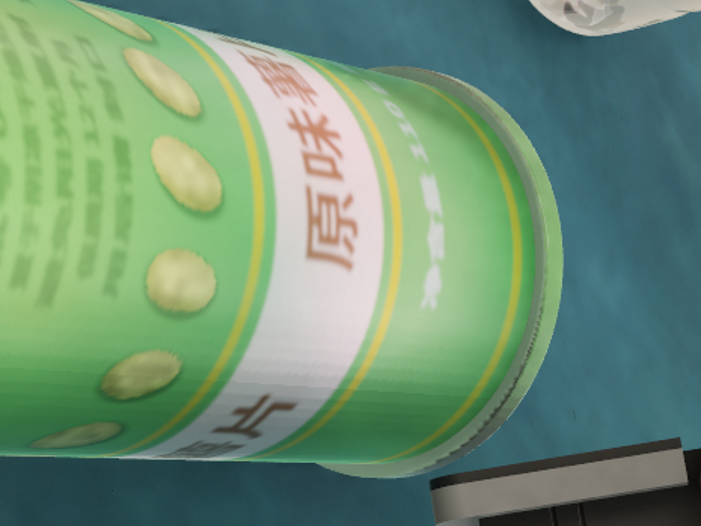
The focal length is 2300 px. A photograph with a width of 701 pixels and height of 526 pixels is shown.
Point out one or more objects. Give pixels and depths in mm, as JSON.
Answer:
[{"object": "green chips can", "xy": [202, 294], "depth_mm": 323}]

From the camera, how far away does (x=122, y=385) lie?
0.321 meters

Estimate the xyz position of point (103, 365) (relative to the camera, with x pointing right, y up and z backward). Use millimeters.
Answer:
(-34, -14, -315)

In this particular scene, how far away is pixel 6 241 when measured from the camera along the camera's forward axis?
0.293 m

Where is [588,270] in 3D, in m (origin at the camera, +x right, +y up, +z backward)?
(0.056, -0.002, -0.538)

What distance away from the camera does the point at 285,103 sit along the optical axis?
34.6 centimetres

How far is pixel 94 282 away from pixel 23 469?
8.4 cm

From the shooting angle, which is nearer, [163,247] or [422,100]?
[163,247]

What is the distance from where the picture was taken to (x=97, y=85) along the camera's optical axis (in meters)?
0.311

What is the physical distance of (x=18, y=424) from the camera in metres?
0.316

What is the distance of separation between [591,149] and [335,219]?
0.713ft

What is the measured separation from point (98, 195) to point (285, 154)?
0.137ft

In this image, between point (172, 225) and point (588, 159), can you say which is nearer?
point (172, 225)

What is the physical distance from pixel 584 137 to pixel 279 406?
21.7cm

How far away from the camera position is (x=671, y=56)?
596 millimetres

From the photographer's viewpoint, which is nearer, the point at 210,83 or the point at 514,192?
the point at 210,83

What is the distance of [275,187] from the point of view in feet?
1.097

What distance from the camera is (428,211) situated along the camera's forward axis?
14.33 inches
